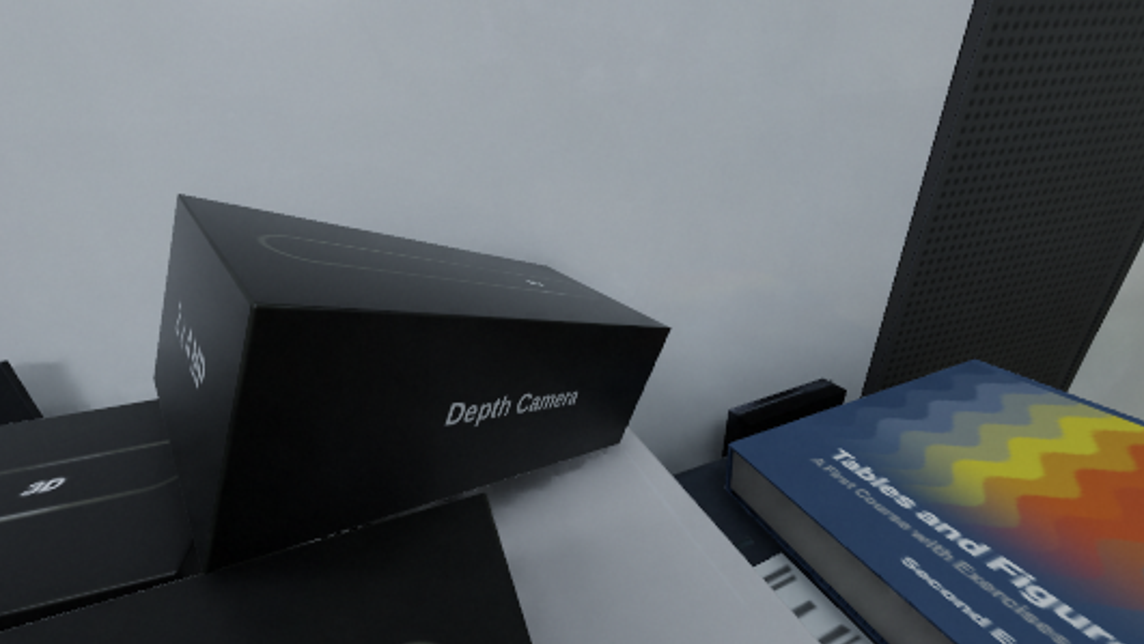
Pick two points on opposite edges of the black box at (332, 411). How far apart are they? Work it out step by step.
True size ≈ 17.3 cm
Edges: (153, 376), (573, 458)
Size in pixels = √((573 - 153)² + (458 - 376)²) = 428 px
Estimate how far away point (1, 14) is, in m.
0.200
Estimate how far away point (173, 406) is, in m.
0.146
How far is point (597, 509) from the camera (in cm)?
21.8
